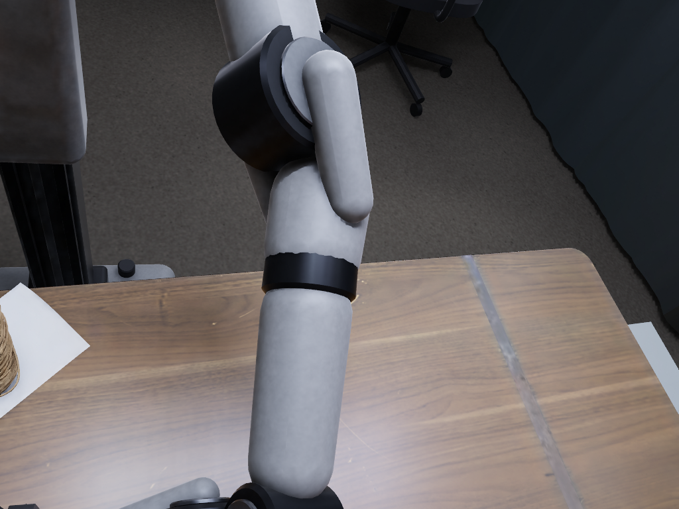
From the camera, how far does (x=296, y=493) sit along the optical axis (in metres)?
0.33

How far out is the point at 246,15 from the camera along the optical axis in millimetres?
360

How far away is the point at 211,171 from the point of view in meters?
1.89

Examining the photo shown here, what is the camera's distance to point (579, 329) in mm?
778

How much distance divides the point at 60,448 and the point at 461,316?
0.48 meters

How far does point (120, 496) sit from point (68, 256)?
0.66m

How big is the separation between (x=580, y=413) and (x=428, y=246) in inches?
50.85

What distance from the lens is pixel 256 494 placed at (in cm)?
32.2

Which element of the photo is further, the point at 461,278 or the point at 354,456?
the point at 461,278

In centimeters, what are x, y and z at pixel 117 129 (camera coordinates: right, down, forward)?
(-74.6, -41.9, 187.7)

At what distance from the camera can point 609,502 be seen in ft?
2.11

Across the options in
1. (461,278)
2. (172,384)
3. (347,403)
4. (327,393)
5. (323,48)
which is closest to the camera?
(327,393)

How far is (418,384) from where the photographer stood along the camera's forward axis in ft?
2.16

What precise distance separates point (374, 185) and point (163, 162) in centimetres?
74.6

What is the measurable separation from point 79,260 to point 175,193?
76.6 cm

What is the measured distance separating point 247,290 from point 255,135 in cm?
32.9

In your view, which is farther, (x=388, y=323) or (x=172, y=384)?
(x=388, y=323)

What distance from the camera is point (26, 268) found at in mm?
1327

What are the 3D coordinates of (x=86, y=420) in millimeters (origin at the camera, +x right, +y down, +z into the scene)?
(-242, 159, 536)

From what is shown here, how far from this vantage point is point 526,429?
66.6 centimetres

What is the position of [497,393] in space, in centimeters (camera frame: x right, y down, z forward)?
(19.3, 16.9, 68.3)

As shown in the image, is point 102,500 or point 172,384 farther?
point 172,384

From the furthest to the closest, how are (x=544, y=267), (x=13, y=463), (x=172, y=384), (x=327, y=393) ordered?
(x=544, y=267), (x=172, y=384), (x=13, y=463), (x=327, y=393)
